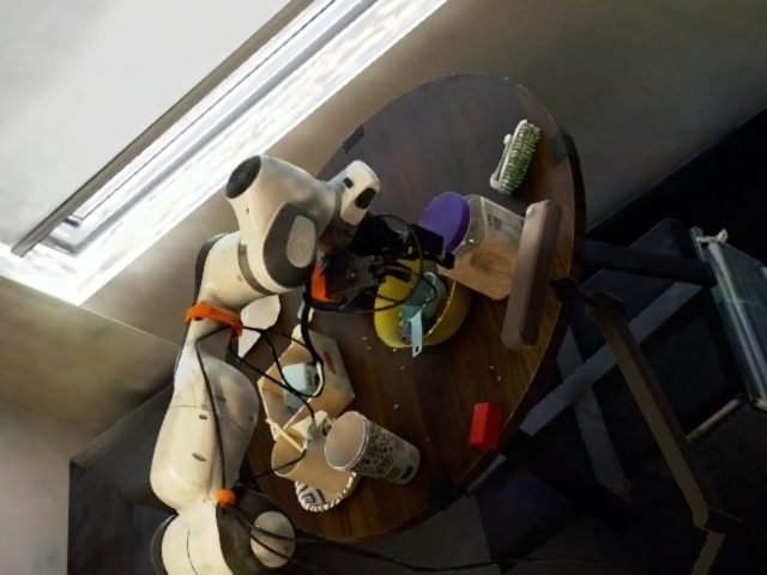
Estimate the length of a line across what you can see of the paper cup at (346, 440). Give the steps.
True size ≈ 8.5 cm
Endpoints: (333, 467), (359, 414)
Size in the image = √((359 - 333)² + (467 - 414)²) = 59 px
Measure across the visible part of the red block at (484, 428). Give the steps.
True size ≈ 6.6 cm
Endpoints: (482, 449), (489, 402)
Size in the image = √((489 - 482)² + (449 - 402)²) = 48 px
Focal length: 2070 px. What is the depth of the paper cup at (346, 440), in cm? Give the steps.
Depth = focal length · true size / size in the image = 2070 · 8.5 / 59 = 298.2 cm
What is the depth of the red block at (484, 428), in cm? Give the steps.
Depth = focal length · true size / size in the image = 2070 · 6.6 / 48 = 284.6 cm
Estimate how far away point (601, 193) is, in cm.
425.1
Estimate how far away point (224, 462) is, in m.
2.540
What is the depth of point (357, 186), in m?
2.760
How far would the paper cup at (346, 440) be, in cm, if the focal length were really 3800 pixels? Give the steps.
Depth = focal length · true size / size in the image = 3800 · 8.5 / 59 = 547.5 cm
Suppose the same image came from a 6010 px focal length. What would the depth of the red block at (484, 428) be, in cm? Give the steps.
Depth = focal length · true size / size in the image = 6010 · 6.6 / 48 = 826.4 cm
